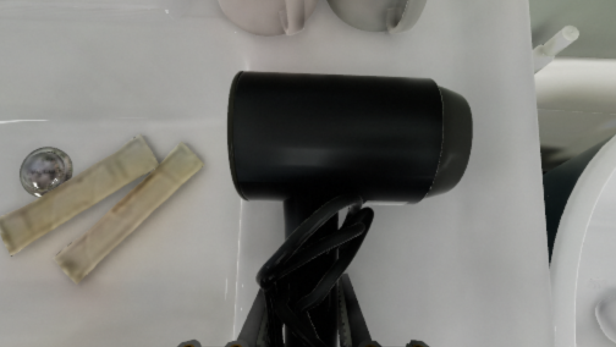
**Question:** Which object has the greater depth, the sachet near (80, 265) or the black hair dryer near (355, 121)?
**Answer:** the sachet

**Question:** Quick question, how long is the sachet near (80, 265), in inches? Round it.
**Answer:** 8 in

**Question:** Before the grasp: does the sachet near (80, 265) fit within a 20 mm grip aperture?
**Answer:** no

